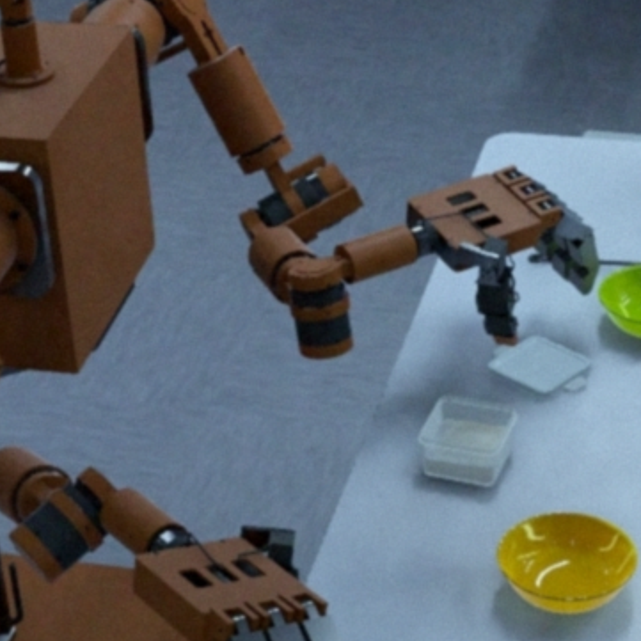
Is the square white kitchenware @ [515, 368] less than 2 metres out from the lens? Return a boolean. -> False
Is the yellow bowl @ [560, 547] less than 1.3 metres out from the lens? Return a boolean. -> False
Is the plastic container @ [450, 455] less than 1 metre out from the lens? Return a boolean. -> False
Is point [105, 54] less than 4 metres out from the lens? Return a boolean. -> True
Is point [148, 515] less than 2.4 metres out from the lens? Return a boolean. -> True
Is point [141, 6] less than 1 metre out from the lens? Return a boolean. -> False
